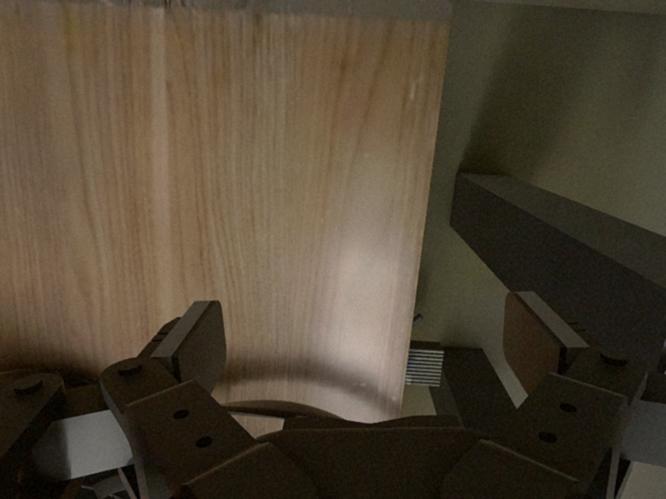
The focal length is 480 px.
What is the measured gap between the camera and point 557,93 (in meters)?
1.182

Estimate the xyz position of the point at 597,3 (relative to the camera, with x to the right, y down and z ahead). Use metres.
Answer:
(0.596, -0.557, 1.074)

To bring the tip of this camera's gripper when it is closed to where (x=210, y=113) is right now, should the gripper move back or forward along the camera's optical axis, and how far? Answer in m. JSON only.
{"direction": "forward", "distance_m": 0.225}

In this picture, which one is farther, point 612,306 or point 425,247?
point 425,247

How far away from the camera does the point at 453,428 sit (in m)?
0.081

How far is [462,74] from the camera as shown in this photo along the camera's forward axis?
1.175m

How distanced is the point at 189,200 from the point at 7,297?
193mm

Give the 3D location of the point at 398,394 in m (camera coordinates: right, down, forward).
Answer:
(0.061, 0.135, 0.442)

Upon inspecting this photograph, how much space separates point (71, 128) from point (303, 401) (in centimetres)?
30.9

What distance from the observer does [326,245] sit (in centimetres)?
40.4

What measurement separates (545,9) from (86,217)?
1156mm

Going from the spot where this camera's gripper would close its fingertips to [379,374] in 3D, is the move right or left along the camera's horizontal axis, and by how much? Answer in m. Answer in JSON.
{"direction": "right", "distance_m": 0.033}

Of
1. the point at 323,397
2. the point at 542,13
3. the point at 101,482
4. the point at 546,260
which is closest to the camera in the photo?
the point at 101,482

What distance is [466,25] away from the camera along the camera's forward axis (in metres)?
1.145

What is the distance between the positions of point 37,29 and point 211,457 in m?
0.412

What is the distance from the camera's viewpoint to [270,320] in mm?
425

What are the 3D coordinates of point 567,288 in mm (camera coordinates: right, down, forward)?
(298, 49, 605)

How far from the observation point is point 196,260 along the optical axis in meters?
0.411

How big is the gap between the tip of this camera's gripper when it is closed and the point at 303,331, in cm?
28.3

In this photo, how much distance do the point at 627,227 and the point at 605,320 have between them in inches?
9.13

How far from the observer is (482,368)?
1267 millimetres

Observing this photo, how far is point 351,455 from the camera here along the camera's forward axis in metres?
0.075

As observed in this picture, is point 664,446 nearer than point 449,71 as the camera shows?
Yes

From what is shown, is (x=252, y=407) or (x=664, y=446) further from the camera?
(x=252, y=407)

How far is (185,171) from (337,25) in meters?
0.166

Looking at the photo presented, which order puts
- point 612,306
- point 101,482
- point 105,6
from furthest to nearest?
1. point 612,306
2. point 101,482
3. point 105,6

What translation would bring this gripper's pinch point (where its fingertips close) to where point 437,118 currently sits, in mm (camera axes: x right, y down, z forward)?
(73, -125, 222)
